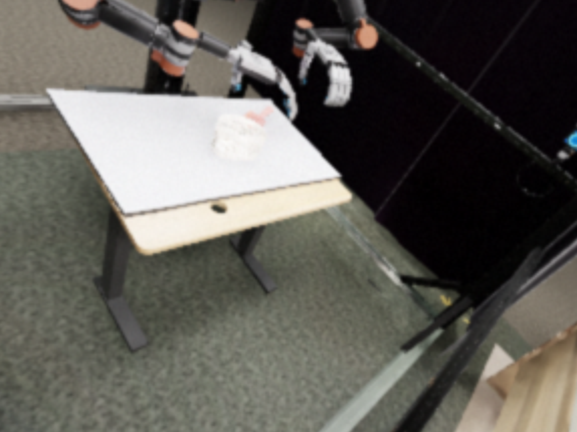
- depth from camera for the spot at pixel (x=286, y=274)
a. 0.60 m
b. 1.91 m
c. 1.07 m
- b
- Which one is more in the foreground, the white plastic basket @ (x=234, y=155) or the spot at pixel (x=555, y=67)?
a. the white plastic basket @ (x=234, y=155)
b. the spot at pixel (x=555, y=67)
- a
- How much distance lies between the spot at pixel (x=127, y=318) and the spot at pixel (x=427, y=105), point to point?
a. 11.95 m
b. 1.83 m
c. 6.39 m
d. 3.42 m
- b
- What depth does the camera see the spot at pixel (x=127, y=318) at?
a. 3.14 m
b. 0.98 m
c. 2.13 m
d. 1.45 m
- d
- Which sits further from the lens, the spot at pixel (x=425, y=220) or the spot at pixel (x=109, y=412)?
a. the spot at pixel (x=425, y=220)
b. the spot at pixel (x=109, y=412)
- a
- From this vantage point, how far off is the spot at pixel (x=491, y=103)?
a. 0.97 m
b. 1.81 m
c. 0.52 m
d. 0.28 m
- b
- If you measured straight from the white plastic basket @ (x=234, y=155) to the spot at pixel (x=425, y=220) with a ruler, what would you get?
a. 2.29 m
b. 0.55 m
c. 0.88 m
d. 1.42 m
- d
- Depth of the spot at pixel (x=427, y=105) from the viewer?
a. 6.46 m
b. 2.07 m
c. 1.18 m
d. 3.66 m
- b
